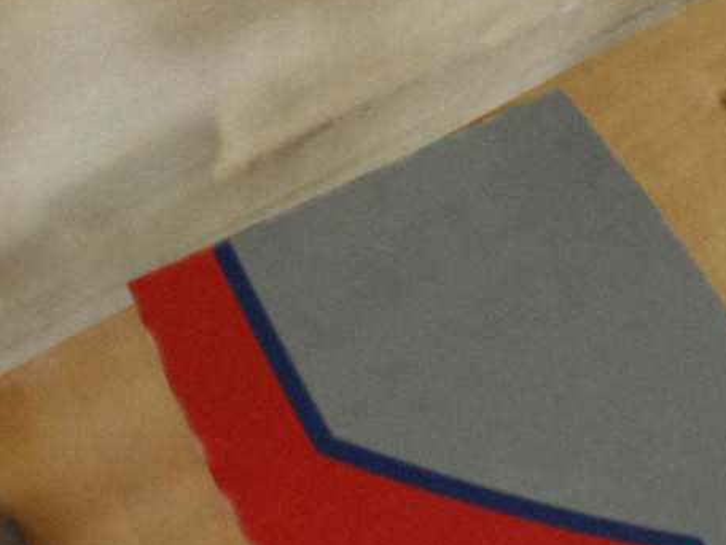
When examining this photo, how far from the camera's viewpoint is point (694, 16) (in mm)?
289

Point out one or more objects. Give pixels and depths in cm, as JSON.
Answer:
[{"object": "red grey box", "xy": [417, 432], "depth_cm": 10.7}]

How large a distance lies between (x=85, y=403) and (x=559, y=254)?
17.0cm

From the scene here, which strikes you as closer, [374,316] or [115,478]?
[374,316]

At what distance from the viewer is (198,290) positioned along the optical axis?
113 mm

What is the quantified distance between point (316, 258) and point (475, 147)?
0.156ft

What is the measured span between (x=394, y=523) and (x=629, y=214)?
89mm

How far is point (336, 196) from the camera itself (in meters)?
0.124

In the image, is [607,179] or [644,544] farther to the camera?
[607,179]

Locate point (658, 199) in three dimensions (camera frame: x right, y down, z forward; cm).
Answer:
(13.9, -3.1, 24.2)

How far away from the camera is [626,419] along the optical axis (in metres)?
0.111

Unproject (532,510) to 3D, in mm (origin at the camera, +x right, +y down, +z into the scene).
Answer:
(33, 47, 103)

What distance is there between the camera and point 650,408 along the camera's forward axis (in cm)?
11.2

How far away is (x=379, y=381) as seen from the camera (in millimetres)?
110

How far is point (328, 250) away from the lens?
0.119m

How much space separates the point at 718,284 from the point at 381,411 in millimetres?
201

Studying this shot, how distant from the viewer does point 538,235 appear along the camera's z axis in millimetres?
125
